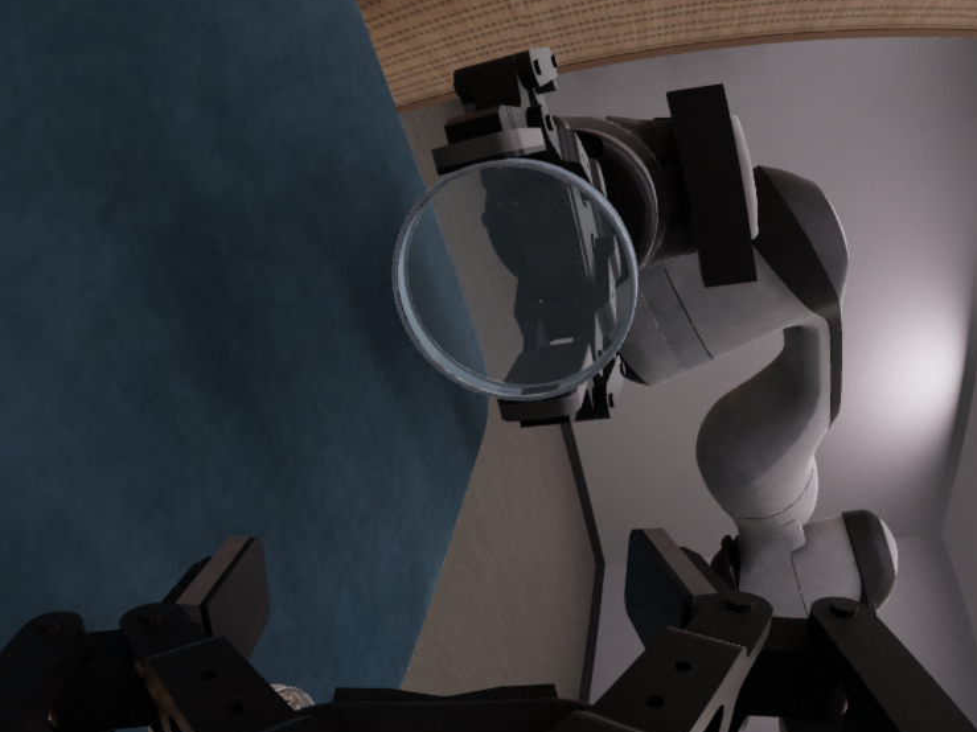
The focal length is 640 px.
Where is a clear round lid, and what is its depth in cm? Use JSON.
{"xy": [529, 291], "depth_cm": 14.8}
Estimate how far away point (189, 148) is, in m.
0.286
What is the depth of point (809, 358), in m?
0.400
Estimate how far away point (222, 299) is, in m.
0.307
